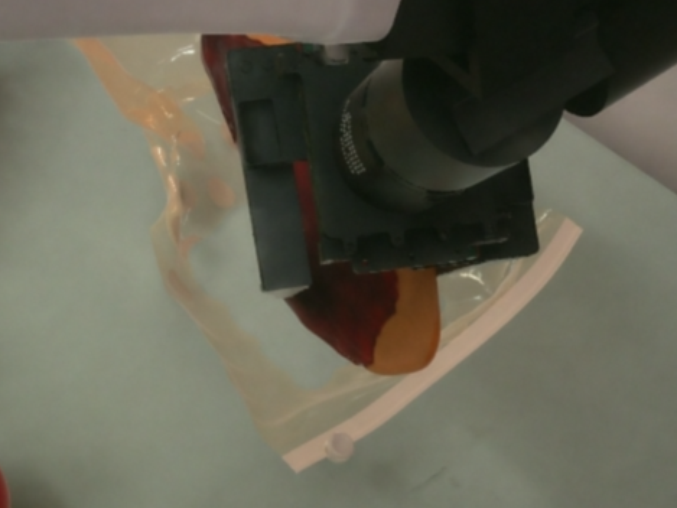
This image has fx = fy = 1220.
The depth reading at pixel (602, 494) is 67 centimeters.
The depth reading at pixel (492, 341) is 76 centimeters.
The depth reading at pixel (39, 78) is 94 centimeters.
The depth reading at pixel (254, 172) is 50 centimeters.
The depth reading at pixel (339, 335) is 55 centimeters.
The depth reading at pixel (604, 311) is 78 centimeters.
